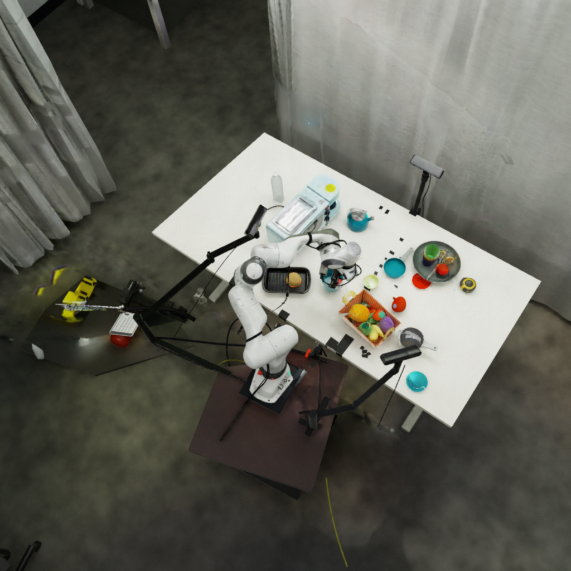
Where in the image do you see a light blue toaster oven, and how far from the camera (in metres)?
(327, 198), 3.109 metres

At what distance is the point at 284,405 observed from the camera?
2808 millimetres

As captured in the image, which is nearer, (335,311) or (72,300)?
(335,311)

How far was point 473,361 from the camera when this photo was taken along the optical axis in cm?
289.8

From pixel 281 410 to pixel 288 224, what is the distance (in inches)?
36.65

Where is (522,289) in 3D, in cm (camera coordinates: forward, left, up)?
(304.5, -120.7, -2.1)

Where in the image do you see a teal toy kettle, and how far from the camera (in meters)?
[357, 224], 3.204 meters

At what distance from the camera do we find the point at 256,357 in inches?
98.63

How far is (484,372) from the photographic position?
2870 mm

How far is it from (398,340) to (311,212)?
30.84 inches

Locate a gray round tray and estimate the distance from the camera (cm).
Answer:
(417, 252), 315.3 cm

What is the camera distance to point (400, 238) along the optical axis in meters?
3.22

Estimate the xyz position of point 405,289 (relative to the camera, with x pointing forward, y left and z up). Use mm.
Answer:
(3086, -620, -19)

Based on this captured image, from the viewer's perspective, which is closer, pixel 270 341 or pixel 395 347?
pixel 270 341

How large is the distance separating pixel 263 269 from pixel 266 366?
1.423ft

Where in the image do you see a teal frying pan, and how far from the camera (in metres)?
(395, 264), 3.148 metres

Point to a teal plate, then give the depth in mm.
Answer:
(414,378), 2876 mm

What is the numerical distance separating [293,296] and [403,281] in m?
0.58

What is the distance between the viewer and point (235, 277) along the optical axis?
259.0cm

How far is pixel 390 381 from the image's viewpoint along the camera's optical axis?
2.88 metres

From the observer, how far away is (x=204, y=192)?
11.238 ft

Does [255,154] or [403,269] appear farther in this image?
[255,154]
